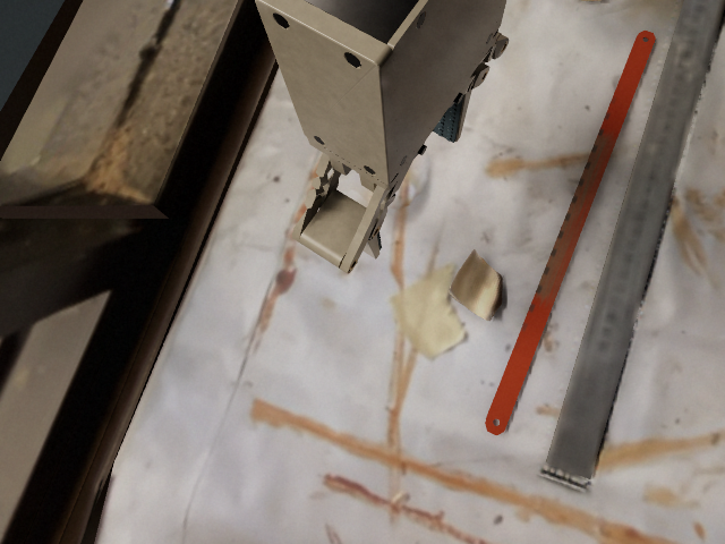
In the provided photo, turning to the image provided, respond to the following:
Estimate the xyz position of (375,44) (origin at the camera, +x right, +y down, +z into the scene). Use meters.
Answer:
(0.003, -0.056, 0.137)

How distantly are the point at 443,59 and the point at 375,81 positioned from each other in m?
0.046

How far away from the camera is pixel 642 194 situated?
353 millimetres

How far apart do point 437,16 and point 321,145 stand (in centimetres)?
7.5

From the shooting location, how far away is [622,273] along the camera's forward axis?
0.341 m

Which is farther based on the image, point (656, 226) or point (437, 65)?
point (656, 226)

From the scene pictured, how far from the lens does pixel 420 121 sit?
0.641 feet

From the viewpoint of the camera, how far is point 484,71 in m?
0.260

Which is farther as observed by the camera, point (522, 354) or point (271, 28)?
point (522, 354)

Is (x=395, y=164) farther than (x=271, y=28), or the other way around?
(x=395, y=164)

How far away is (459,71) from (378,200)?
0.058m

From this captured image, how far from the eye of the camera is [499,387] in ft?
1.081

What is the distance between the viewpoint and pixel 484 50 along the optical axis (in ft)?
0.714

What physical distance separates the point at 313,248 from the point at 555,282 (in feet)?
0.566

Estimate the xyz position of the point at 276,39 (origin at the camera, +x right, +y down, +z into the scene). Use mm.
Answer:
(-24, -66, 156)

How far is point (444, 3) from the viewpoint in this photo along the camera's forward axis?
0.150m

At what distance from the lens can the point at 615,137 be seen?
36.4 centimetres
